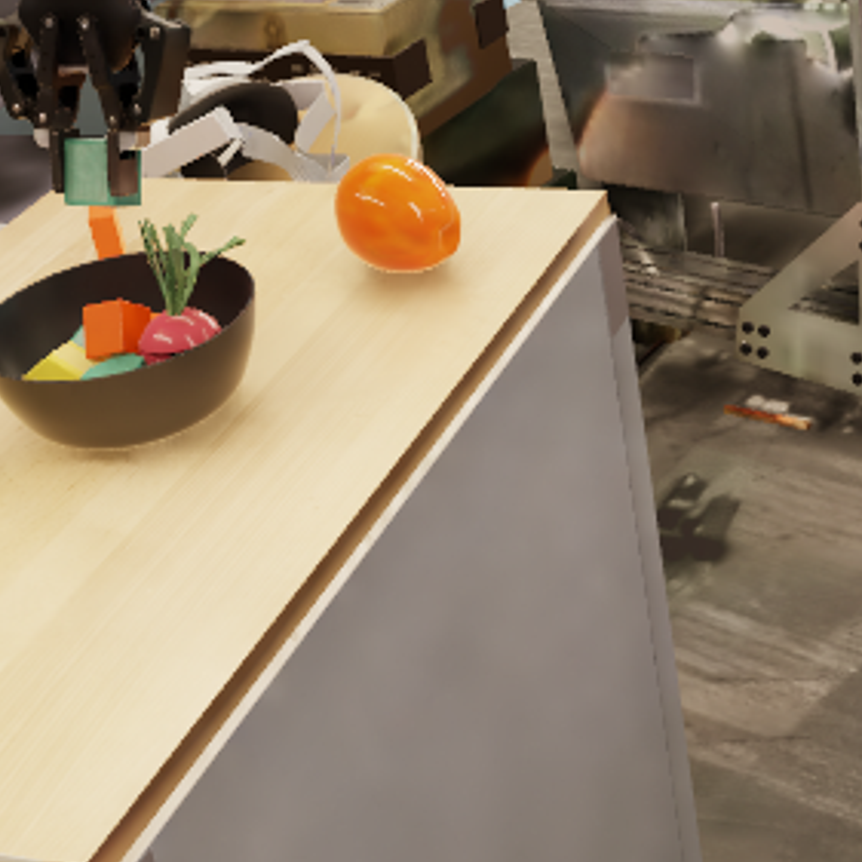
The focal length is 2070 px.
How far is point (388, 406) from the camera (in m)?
1.24
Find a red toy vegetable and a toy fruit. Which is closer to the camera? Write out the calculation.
Red toy vegetable: at (161, 338), depth ≈ 122.6 cm
Toy fruit: at (418, 234), depth ≈ 135.4 cm
Depths: 122.6 < 135.4
Closer: red toy vegetable
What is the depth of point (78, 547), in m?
1.14
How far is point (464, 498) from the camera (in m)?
1.26
